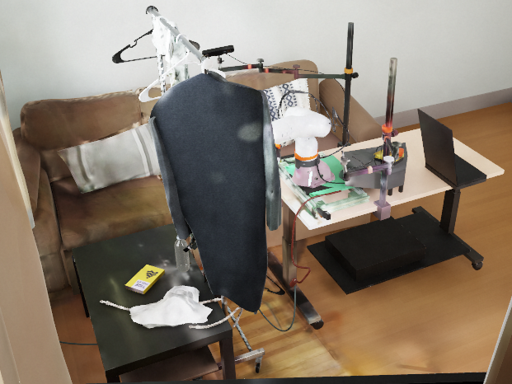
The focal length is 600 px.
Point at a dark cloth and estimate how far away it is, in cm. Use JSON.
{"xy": [213, 147], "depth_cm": 227.3}
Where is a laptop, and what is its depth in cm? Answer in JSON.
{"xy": [441, 137], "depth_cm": 297.5}
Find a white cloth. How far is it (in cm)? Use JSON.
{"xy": [171, 311], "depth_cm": 268.0}
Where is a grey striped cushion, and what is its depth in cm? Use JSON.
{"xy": [107, 161], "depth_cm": 362.0}
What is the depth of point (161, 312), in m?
2.668
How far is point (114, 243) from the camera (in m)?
3.173
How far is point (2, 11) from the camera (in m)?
3.518
